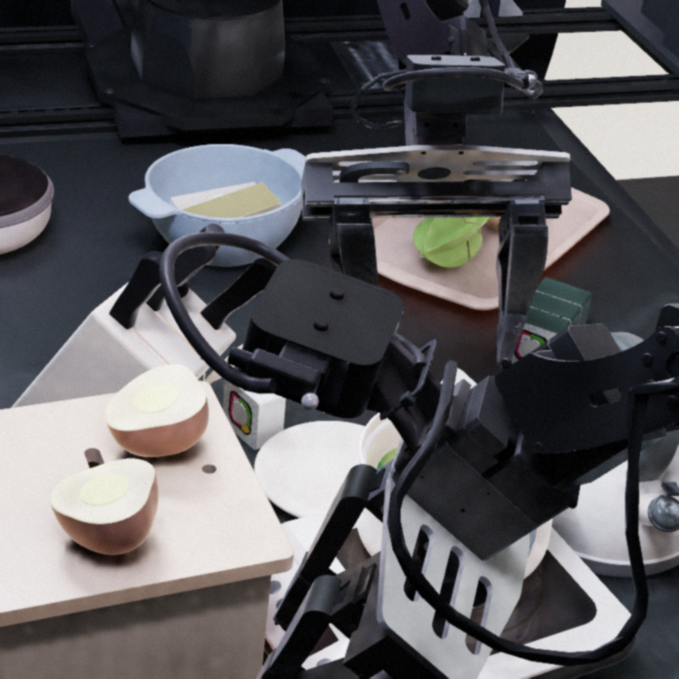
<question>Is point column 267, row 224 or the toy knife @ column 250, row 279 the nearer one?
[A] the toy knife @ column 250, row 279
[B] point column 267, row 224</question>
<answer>A</answer>
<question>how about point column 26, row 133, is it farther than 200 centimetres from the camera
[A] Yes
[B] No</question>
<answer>B</answer>
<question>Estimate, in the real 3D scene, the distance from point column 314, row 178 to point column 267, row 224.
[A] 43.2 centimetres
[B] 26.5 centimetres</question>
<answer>B</answer>
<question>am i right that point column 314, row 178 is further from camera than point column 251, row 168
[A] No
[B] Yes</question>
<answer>A</answer>
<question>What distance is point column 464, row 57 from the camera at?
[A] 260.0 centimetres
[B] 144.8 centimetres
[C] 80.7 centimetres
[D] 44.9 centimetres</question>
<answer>C</answer>
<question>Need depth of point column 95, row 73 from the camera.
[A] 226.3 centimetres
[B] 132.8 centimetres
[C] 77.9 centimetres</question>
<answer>B</answer>
